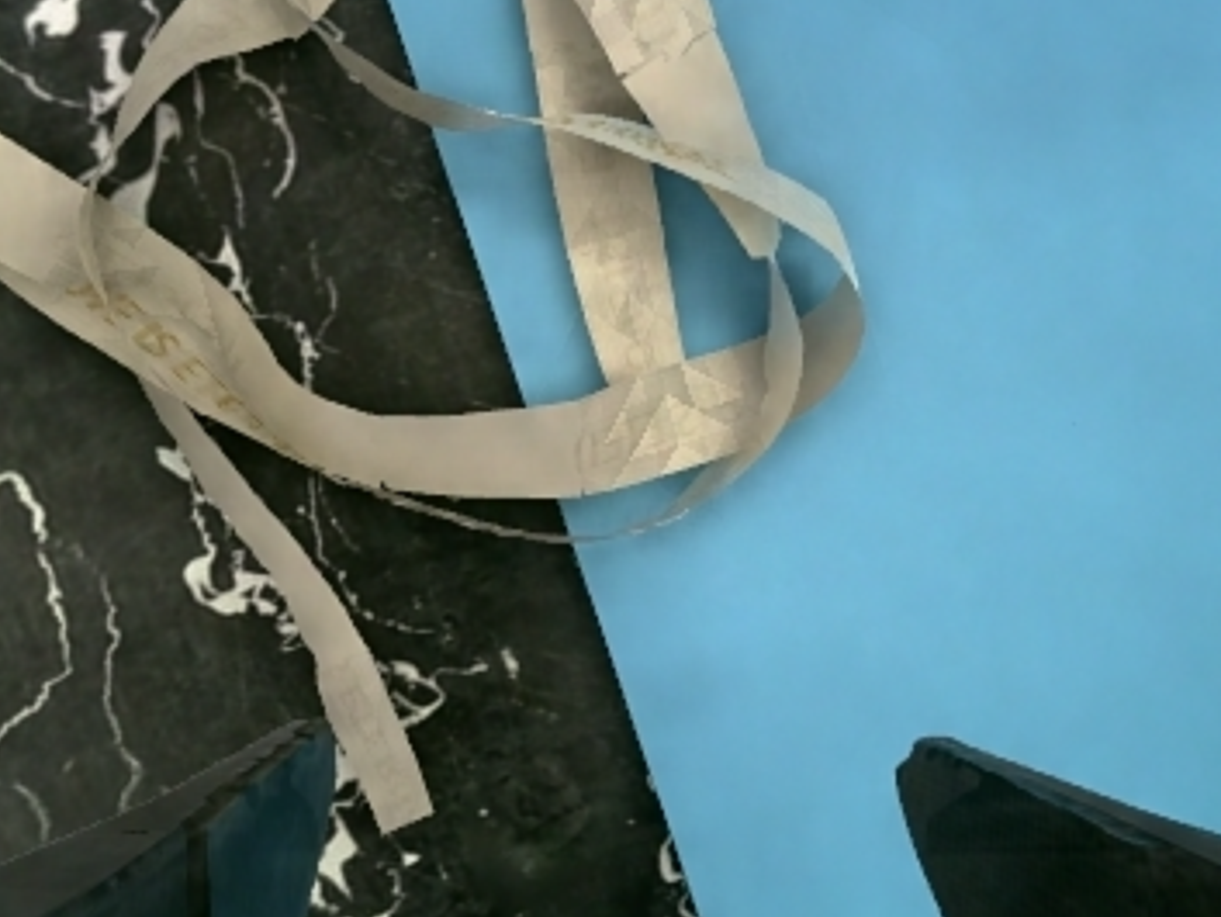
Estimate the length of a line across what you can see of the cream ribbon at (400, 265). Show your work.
Physical size ≈ 15.0 cm
Edges: (176, 442), (712, 20)
Size in the image = √((712 − 176)² + (442 − 20)²) = 682 px
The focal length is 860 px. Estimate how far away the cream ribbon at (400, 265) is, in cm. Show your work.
Depth = focal length × physical size ÷ size in the image = 860 × 15.0 ÷ 682 = 18.9 cm
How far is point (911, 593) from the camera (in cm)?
21.8
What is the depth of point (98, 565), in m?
0.21
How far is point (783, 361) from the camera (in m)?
0.20
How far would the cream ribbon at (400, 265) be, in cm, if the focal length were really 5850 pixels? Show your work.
Depth = focal length × physical size ÷ size in the image = 5850 × 15.0 ÷ 682 = 128.7 cm
